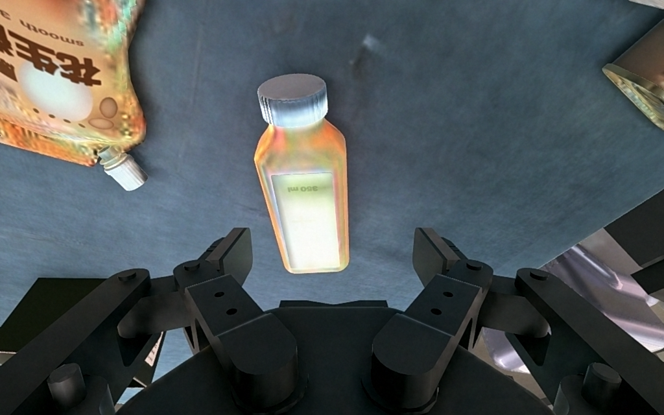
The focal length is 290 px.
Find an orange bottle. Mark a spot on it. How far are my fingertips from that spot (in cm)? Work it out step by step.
Where the fingertips would meet: at (332, 241), depth ~ 15.1 cm
Orange bottle: at (288, 167), depth ~ 18.8 cm
Ahead = object depth - fingertip depth = 18.8 - 15.1 = 3.7 cm
Right of the fingertips ~ -2.8 cm
Down from the fingertips ~ -4.3 cm
Distance = sqrt(ahead**2 + right**2 + down**2) = sqrt(3.7**2 + (-2.8)**2 + (-4.3)**2) = 6.3 cm
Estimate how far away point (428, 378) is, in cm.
5.1
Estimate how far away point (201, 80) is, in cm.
18.9
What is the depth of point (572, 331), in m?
0.072
